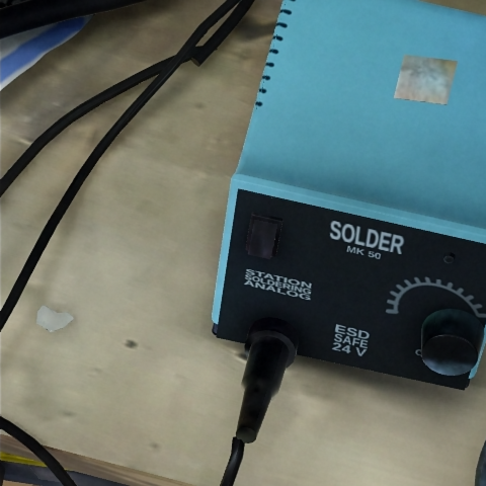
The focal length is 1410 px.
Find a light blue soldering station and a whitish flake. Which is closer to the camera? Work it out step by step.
Light blue soldering station: at (351, 219), depth ~ 53.1 cm
Whitish flake: at (64, 319), depth ~ 60.6 cm
Compare the depths: 53.1 < 60.6
Closer: light blue soldering station
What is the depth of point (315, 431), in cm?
59.6
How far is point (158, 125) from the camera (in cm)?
64.3
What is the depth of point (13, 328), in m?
0.61
